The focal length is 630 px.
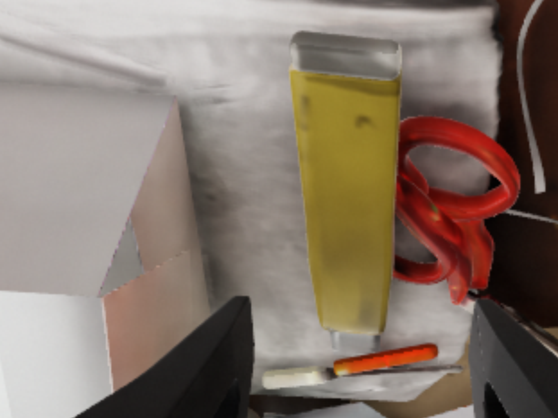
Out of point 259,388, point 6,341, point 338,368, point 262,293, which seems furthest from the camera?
point 259,388

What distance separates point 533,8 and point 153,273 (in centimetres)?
12.4

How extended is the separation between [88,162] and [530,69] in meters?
0.124

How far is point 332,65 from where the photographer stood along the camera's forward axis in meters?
0.146

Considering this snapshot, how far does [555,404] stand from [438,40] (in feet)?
0.388

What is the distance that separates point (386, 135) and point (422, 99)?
0.028m

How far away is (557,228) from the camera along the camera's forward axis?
0.218 m

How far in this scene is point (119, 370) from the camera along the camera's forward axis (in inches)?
6.04

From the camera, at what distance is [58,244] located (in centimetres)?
14.9

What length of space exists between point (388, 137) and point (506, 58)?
45 mm

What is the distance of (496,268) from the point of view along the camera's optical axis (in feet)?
0.781

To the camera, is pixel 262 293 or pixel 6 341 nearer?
pixel 6 341

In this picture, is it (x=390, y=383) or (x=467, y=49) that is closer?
(x=467, y=49)

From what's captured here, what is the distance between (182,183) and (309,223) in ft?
0.137

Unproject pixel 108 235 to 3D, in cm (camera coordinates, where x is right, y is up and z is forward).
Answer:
(-3.8, -0.6, 15.1)

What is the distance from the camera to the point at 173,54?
180mm

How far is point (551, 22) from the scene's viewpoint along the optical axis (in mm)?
161

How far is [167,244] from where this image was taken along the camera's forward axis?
0.629ft

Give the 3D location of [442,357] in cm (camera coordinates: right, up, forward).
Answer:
(7.4, -6.7, 27.9)

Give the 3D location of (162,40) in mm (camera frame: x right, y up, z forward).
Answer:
(-31, 47, 177)

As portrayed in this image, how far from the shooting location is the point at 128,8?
17.2 centimetres

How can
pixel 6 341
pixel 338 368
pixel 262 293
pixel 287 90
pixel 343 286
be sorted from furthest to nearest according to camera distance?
pixel 338 368
pixel 262 293
pixel 343 286
pixel 287 90
pixel 6 341
